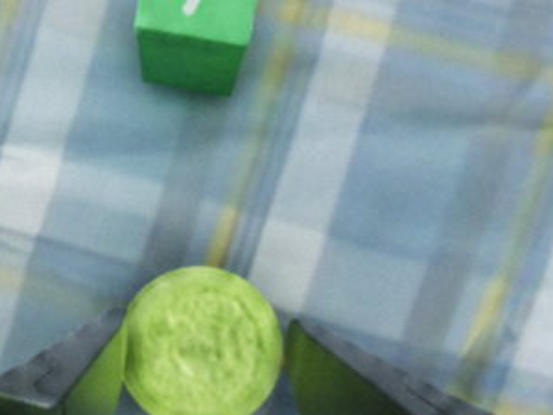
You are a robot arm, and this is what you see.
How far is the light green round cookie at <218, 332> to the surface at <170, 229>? approx. 1.7 inches
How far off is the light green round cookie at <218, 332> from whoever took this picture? approx. 4.2 inches
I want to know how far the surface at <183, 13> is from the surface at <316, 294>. approx. 3.6 inches
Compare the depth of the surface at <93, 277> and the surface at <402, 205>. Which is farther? the surface at <402, 205>
